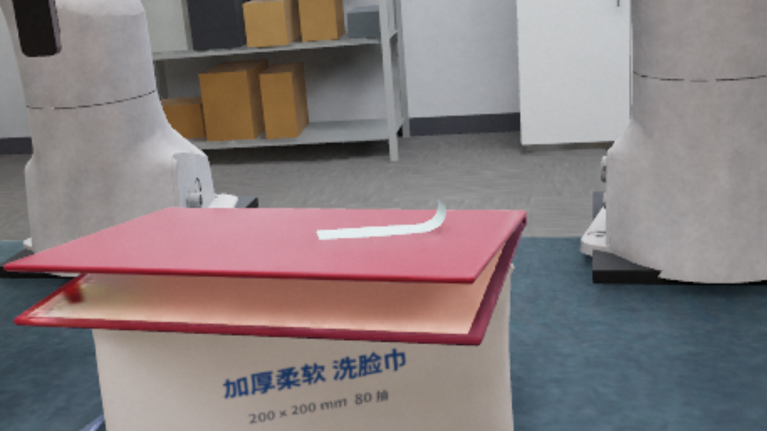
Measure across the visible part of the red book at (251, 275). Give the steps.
True span ≈ 21.9 cm
Edges: (80, 274), (506, 277)
Span in pixels = √((506 - 80)² + (277 - 274)²) = 426 px
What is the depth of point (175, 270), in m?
0.41
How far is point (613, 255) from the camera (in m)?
0.71
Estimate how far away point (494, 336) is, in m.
0.48
